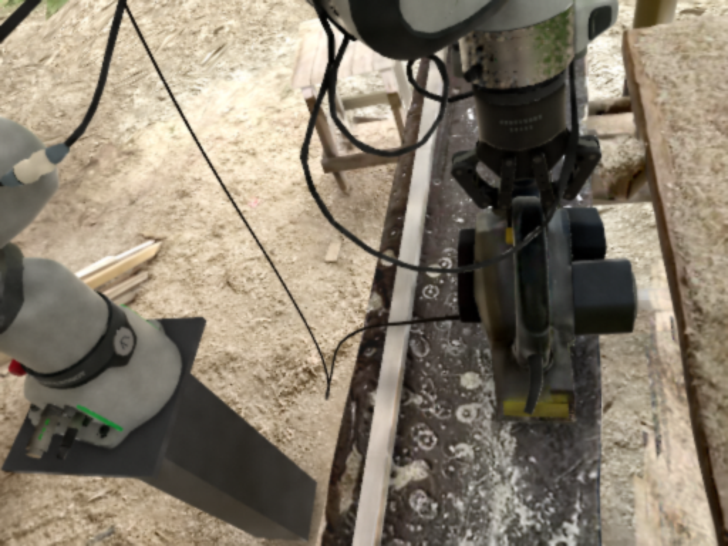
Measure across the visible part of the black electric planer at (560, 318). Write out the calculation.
Physical size ≈ 15.8 cm
Edges: (489, 345), (636, 291)
Size in the image = √((636 - 489)² + (345 - 291)²) = 157 px
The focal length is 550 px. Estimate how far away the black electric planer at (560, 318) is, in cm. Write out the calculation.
Depth = focal length · physical size / size in the image = 550 · 15.8 / 157 = 55.4 cm
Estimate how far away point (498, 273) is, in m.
0.597
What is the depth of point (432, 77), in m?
0.980
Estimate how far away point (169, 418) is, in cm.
71.6
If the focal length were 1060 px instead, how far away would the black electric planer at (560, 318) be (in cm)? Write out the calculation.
Depth = focal length · physical size / size in the image = 1060 · 15.8 / 157 = 106.7 cm
